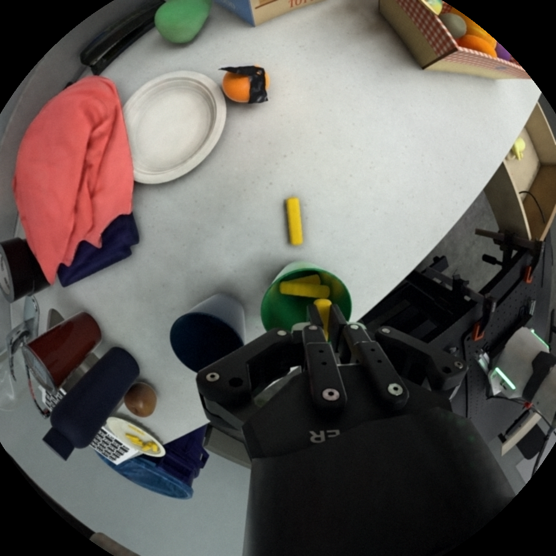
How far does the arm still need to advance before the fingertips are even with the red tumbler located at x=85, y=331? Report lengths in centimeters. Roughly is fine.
~6 centimeters
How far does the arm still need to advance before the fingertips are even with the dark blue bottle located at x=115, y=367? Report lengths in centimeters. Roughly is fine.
~5 centimeters
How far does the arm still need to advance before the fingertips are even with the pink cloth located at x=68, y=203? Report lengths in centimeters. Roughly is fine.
~4 centimeters
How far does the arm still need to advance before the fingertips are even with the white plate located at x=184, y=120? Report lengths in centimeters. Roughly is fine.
~9 centimeters
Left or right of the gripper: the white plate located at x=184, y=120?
Left
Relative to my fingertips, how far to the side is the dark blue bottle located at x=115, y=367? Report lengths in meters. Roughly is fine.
0.29 meters to the left
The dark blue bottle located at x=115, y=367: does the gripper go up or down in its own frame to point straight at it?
Down
